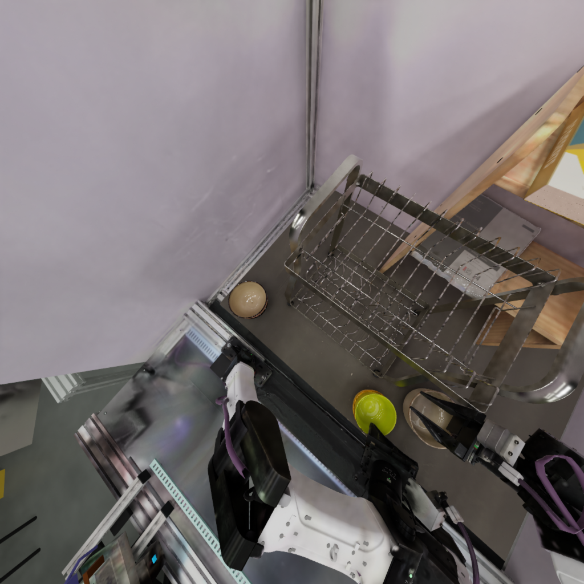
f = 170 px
How far from the camera would you say the spot at pixel (69,337) is in centimeters? A rough figure will do.

40 cm

Quick one: depth of the dark-rimmed bowl at (244,294) in centimeters? A rough figure will do.

64 cm

Which object lies further away from the lens, the green bowl at (371,406) or the wooden shelf at (501,171)?

The green bowl

What distance separates the silver dish rack at (512,342) from the camera in centimeters? A rough figure will do.

26 cm

What is the Euclidean distance between the wooden shelf at (501,171) and the spot at pixel (300,430) in centimeters? A rough figure will do.

75 cm

